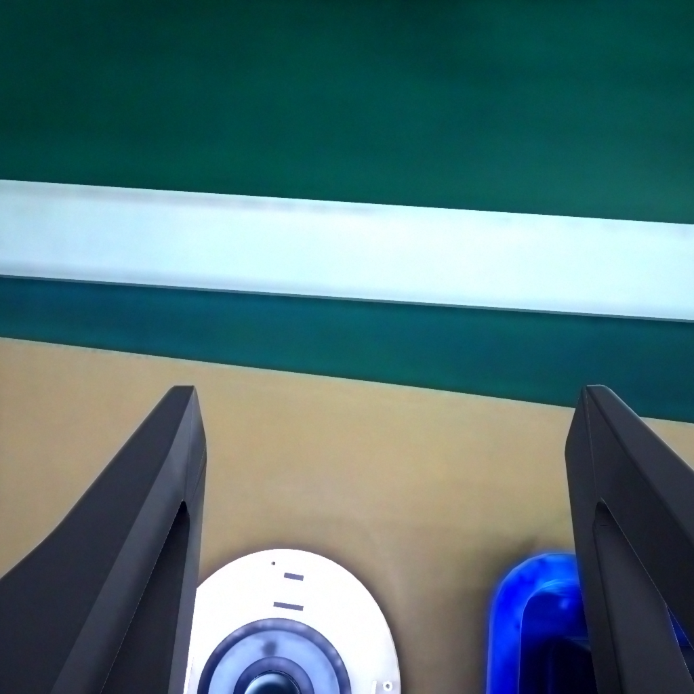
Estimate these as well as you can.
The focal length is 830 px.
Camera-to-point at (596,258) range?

Approximately 292 mm.

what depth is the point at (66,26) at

Approximately 324 mm.

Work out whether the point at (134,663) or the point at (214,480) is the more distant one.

The point at (214,480).

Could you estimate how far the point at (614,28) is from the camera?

Approximately 323 mm.

